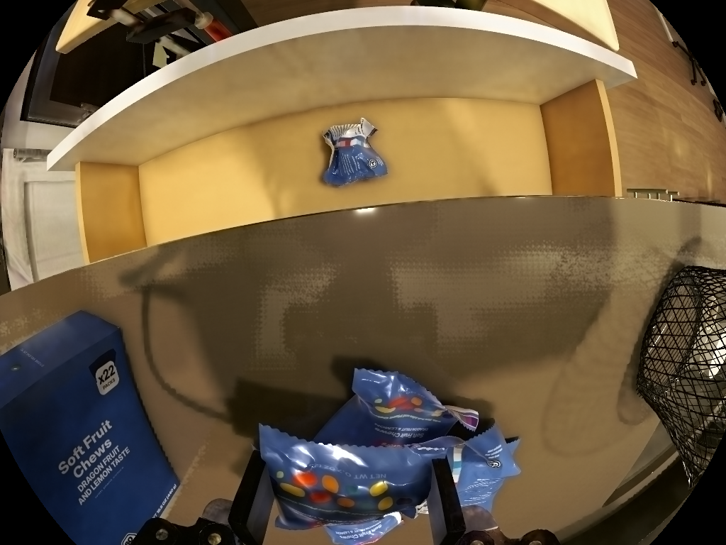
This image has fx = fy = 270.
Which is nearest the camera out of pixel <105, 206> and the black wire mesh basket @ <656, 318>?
the black wire mesh basket @ <656, 318>
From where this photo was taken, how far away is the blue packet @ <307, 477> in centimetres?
7.9 cm
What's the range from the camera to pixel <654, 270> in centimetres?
10.9 cm
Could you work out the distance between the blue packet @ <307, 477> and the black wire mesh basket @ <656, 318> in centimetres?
23.1 cm
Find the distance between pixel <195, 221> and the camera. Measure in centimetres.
28.2 cm
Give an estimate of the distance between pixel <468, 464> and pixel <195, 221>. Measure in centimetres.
35.2 cm
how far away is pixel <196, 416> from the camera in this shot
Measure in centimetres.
13.5 cm
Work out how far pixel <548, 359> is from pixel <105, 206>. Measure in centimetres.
43.3 cm
